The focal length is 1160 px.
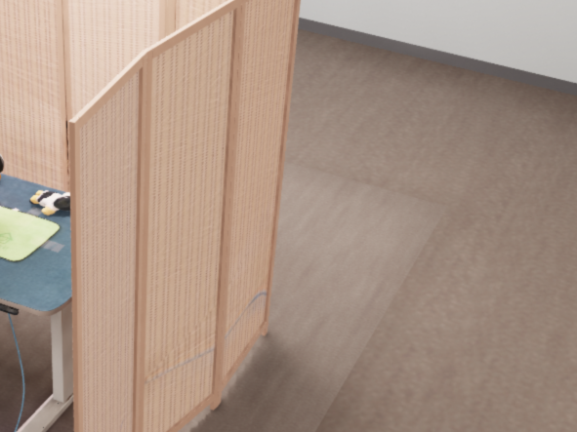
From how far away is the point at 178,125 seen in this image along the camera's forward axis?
3748 mm

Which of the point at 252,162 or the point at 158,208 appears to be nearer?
the point at 158,208

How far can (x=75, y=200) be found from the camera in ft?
10.26

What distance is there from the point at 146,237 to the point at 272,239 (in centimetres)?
111.7

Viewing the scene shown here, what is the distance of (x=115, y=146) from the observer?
3.36 meters

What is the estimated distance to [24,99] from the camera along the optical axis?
506.7cm

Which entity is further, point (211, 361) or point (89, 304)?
point (211, 361)

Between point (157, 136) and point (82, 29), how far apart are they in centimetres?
122.8

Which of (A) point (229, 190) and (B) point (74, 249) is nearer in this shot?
(B) point (74, 249)

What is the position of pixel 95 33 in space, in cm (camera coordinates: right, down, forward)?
(-78.0, -73.6, 466.4)

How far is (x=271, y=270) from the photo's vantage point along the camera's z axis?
16.115 ft

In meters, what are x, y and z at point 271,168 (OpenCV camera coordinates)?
(-0.066, -0.189, 4.571)

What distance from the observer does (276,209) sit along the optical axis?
474.1 centimetres

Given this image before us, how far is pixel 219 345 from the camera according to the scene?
4519 mm

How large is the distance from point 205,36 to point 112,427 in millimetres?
1356

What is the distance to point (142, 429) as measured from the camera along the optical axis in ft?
13.84

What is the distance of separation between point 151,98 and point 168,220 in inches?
20.37
